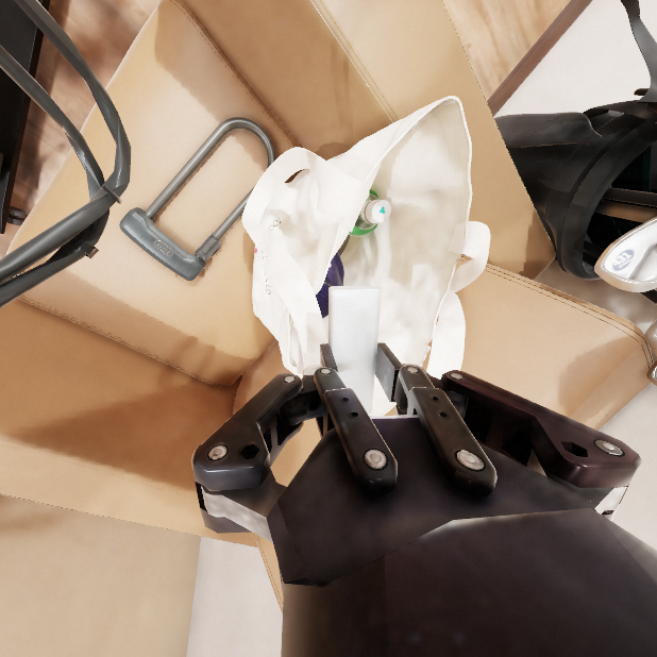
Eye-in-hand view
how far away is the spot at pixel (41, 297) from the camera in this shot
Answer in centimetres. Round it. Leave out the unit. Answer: 38
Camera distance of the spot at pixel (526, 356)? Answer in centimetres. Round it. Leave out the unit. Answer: 32
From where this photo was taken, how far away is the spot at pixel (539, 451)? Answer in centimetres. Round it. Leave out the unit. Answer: 9
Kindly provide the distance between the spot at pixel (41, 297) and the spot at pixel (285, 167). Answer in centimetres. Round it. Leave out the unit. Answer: 49
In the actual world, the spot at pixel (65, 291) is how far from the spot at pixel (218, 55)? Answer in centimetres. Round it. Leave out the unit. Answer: 47
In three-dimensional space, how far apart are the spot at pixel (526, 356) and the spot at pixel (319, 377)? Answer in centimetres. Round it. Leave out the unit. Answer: 31
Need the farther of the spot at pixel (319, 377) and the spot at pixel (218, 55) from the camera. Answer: spot at pixel (218, 55)
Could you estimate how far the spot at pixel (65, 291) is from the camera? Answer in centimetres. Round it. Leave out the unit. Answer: 39
